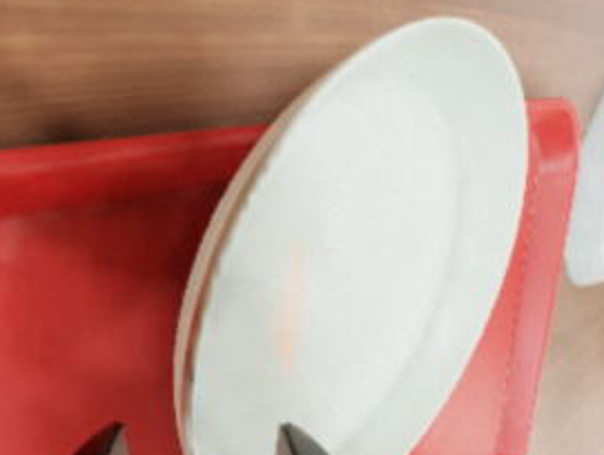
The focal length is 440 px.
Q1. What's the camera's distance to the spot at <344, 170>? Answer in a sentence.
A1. The range from the camera to the spot at <344, 170> is 158 millimeters.

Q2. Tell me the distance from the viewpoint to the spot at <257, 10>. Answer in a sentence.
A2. The range from the camera to the spot at <257, 10> is 154 millimeters.

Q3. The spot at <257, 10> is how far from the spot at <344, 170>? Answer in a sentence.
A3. The Euclidean distance from the spot at <344, 170> to the spot at <257, 10> measures 57 millimeters.

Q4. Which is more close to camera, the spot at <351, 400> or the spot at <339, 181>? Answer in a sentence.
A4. Between the spot at <351, 400> and the spot at <339, 181>, the one closer to the camera is the spot at <339, 181>.

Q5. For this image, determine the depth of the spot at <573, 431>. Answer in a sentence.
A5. The spot at <573, 431> has a depth from the camera of 579 millimeters.

